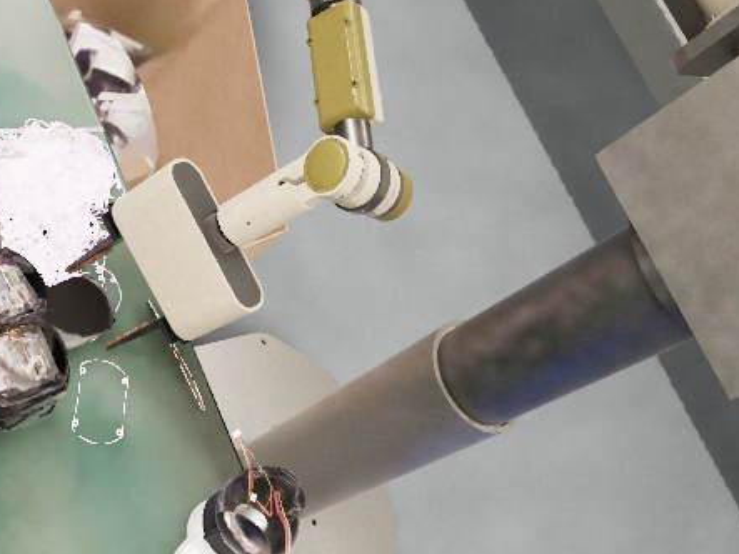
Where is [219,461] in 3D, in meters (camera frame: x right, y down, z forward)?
(-0.161, 0.198, 0.875)

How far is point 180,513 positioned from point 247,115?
45.80 inches

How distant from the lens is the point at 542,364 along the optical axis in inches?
37.42

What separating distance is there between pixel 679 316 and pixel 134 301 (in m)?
0.561

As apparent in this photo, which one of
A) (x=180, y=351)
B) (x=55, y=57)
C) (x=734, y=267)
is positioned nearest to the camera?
(x=734, y=267)

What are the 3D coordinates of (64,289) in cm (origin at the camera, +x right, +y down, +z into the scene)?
(-30.4, 1.2, 80.5)

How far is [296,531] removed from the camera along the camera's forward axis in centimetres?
78.4

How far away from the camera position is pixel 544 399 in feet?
3.270

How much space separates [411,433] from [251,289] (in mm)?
412

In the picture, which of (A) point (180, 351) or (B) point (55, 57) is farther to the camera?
(B) point (55, 57)

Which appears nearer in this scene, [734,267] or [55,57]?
[734,267]

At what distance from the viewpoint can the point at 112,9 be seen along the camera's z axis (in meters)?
1.808

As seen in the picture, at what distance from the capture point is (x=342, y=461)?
117.6 centimetres

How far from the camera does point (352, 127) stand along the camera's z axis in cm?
71.8

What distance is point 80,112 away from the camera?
3.200 feet

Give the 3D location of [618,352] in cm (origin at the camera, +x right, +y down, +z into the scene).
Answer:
(26.1, 8.1, 90.6)

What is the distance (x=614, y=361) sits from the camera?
919mm

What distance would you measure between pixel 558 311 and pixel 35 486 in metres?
0.565

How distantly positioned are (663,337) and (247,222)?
0.450 metres

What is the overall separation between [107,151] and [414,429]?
51.7 centimetres

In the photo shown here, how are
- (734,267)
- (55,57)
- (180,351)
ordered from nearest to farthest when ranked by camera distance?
(734,267) < (180,351) < (55,57)

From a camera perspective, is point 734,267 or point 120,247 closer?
point 734,267

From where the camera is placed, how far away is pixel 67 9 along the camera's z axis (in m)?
1.765
